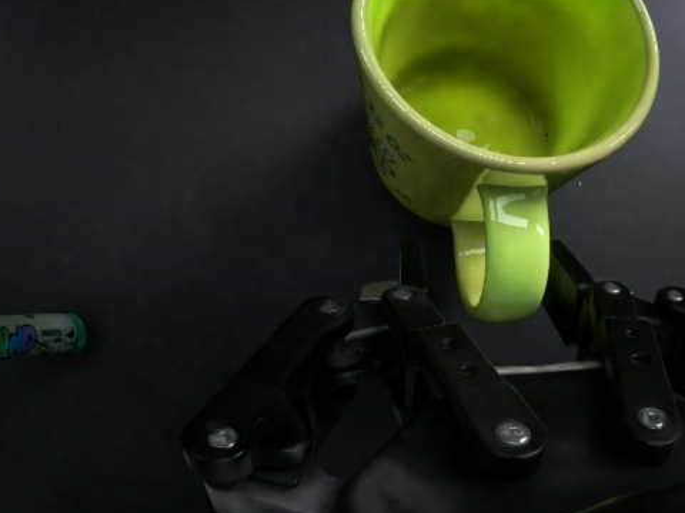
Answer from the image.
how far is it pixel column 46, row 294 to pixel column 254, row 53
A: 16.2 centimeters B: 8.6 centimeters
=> A: 16.2 centimeters
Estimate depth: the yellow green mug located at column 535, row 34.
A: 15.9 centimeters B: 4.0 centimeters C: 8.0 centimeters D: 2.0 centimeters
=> A: 15.9 centimeters
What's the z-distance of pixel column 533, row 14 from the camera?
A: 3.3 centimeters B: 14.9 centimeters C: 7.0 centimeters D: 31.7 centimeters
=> B: 14.9 centimeters
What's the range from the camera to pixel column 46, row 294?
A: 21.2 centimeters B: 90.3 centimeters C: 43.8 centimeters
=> A: 21.2 centimeters
